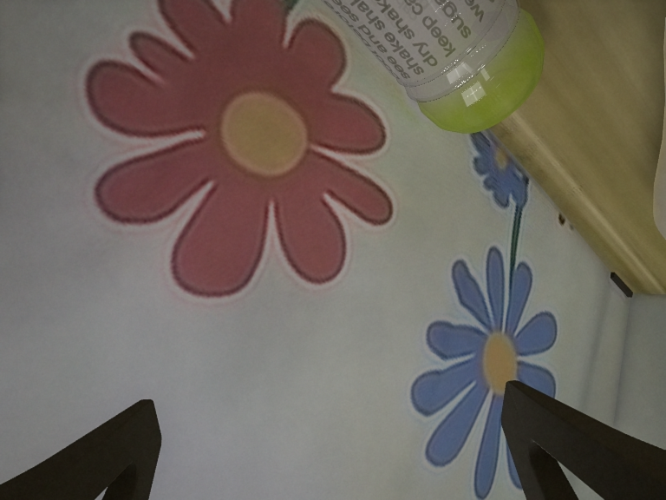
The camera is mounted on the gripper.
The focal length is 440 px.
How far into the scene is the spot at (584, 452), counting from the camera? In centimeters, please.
about 8.0 cm

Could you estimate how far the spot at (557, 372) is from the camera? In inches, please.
about 13.5 in

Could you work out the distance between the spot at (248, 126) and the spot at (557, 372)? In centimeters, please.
about 29.7 cm

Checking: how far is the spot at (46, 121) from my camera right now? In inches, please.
about 6.2 in

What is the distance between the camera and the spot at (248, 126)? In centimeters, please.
about 20.2 cm

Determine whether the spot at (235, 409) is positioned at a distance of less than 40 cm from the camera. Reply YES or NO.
YES

